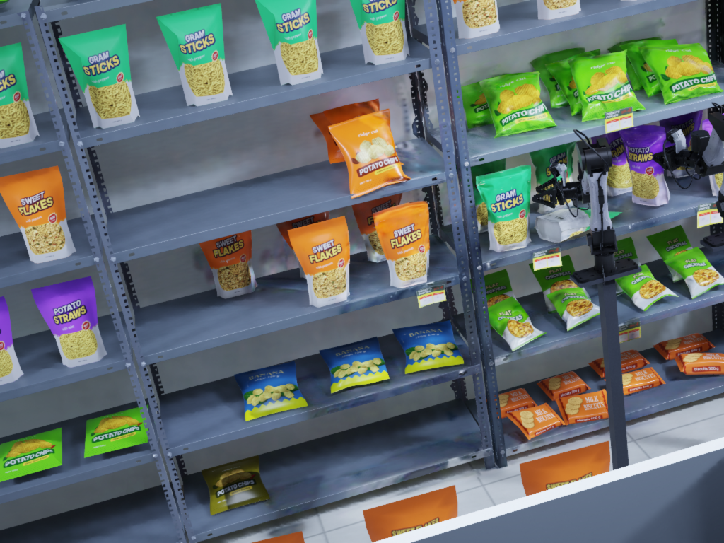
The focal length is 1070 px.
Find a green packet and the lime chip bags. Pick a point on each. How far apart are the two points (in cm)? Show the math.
Green packet: at (505, 187), depth ~ 359.6 cm
Lime chip bags: at (520, 100), depth ~ 361.2 cm
Difference in the image plane ~ 30.0 cm
Depth difference = 361.2 - 359.6 = 1.6 cm
Total distance = sqrt(difference in the image plane**2 + depth difference**2) = sqrt(30.0**2 + 1.6**2) = 30.0 cm
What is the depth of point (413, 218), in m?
3.541
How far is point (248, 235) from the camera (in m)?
3.720
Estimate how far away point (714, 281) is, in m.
3.917
